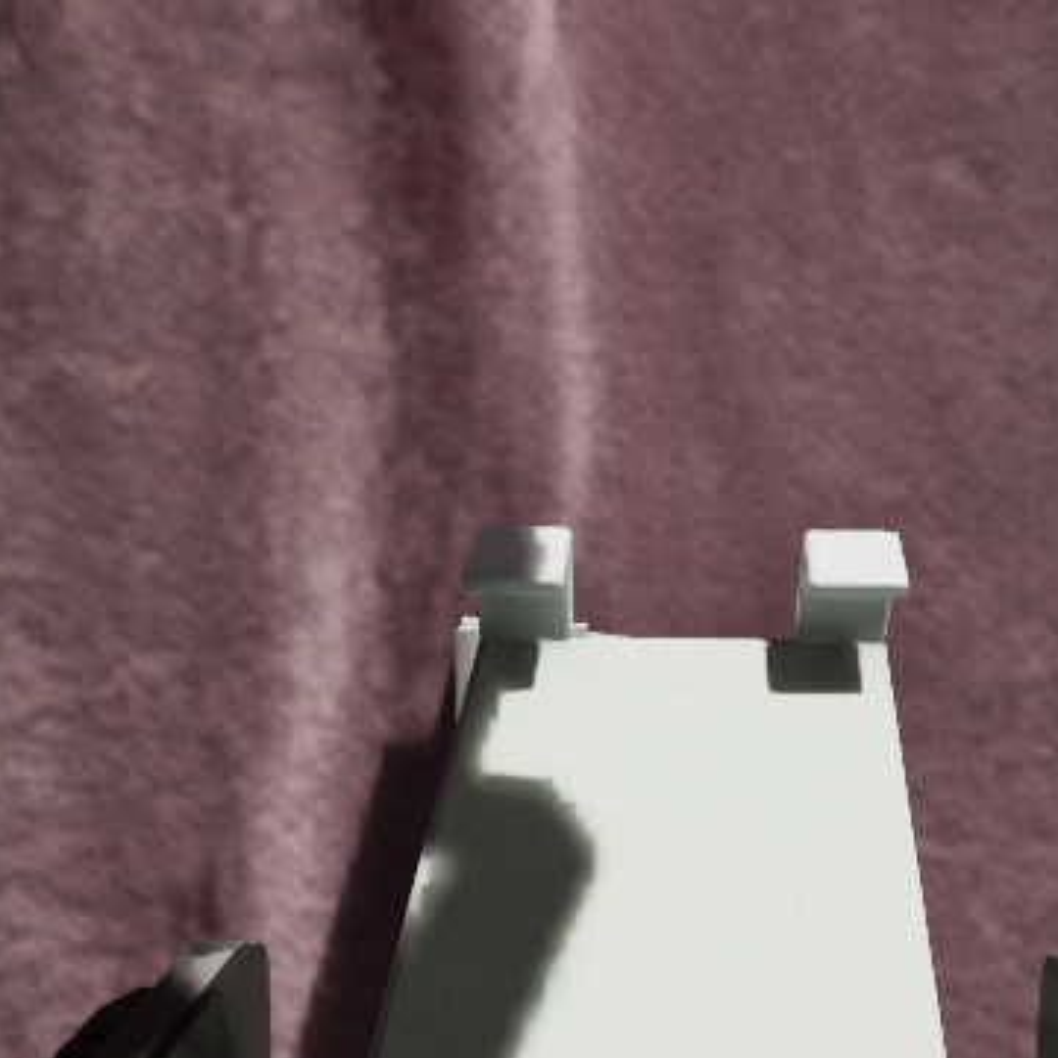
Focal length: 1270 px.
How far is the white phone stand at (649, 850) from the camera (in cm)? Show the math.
Actual size ~ 6.1 cm
Edges: (423, 850), (913, 850)
Apparent size = 913 - 423 = 490 px
Distance from the camera = focal length * actual size / apparent size = 1270 * 6.1 / 490 = 15.8 cm
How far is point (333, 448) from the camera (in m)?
0.207
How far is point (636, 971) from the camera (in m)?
0.142
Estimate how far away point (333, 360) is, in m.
0.205
